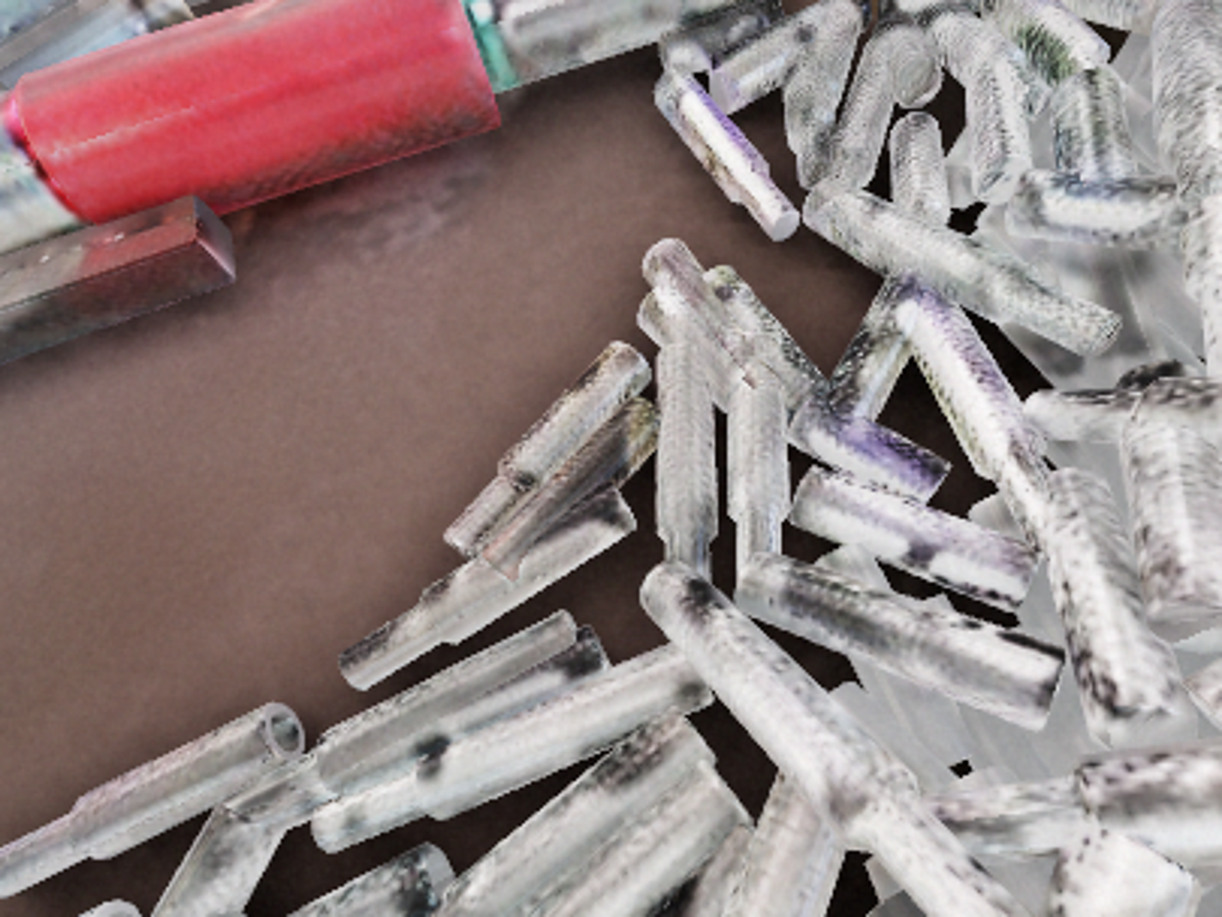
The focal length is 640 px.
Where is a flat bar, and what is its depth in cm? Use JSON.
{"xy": [79, 266], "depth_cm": 12.1}
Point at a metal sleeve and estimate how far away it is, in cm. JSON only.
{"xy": [994, 161], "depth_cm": 10.0}
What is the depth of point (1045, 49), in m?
0.111
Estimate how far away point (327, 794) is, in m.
0.079
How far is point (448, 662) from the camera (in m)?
0.092
